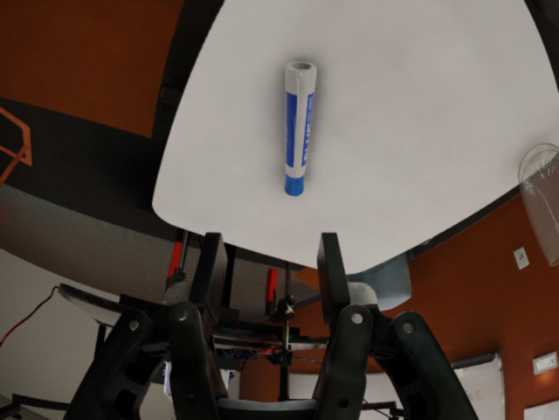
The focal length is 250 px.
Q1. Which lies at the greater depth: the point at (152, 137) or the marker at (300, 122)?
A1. the point at (152, 137)

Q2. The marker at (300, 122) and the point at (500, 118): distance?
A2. 7.1 in

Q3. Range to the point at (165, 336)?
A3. 2.9 in

